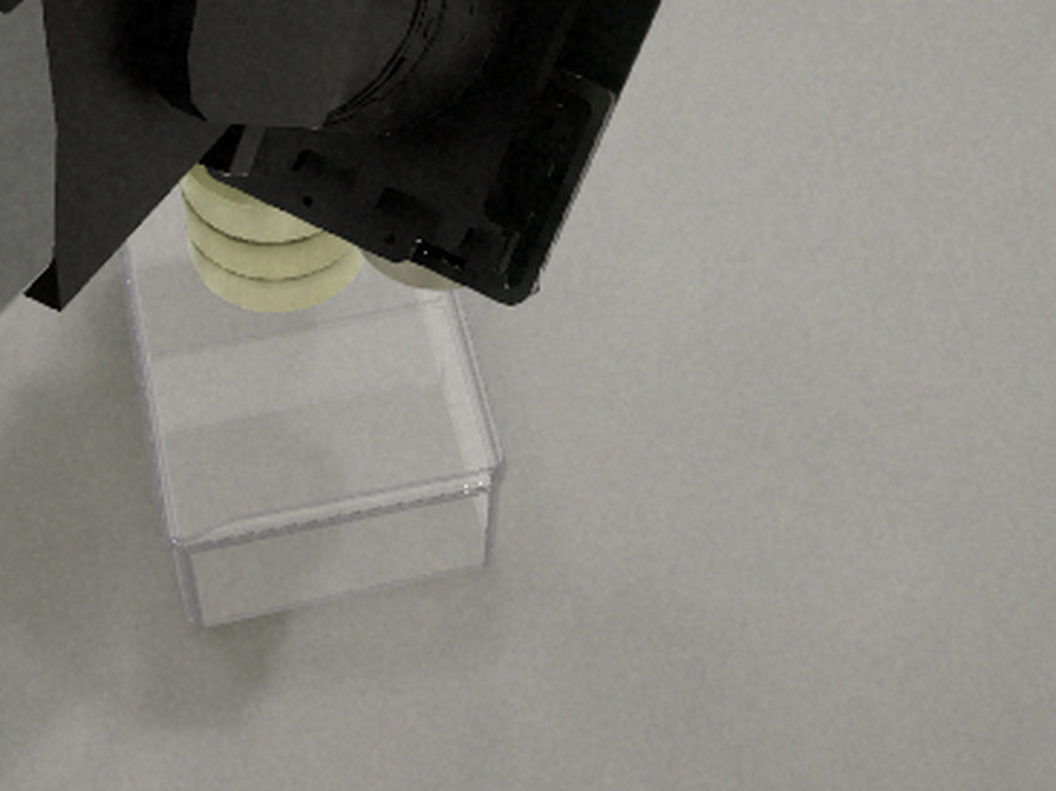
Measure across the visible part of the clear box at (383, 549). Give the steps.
Actual size ≈ 9.8 cm
Endpoints: (182, 589), (495, 528)
Apparent size = √((495 − 182)² + (589 − 528)²) = 319 px
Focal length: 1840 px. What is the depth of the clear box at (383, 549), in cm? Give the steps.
Distance from the camera = focal length × actual size ÷ apparent size = 1840 × 9.8 ÷ 319 = 56.5 cm
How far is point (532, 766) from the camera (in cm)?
55.7
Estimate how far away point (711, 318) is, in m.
0.657
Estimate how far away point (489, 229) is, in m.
0.372
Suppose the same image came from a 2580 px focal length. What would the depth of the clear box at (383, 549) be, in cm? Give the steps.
Distance from the camera = focal length × actual size ÷ apparent size = 2580 × 9.8 ÷ 319 = 79.3 cm
